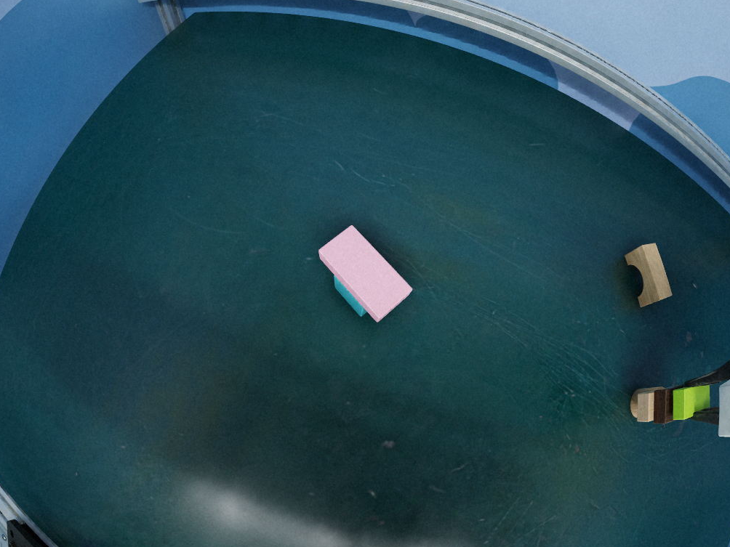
Taking depth into account, the natural wood arch block at (645, 261) and the pink block at (363, 258) are 11.2 inches apart.
Taking depth into account, point (72, 99) and point (225, 322) are 17.4 inches apart.
Taking depth into account, the green block at (688, 402) and point (539, 241) are 7.8 inches apart.
Taking depth into account, point (456, 137) and point (14, 367) are 20.8 inches apart.
Taking depth into account, point (363, 348) and point (182, 237) are 7.0 inches apart.
The camera is separated from point (182, 237) by 9.8 inches.
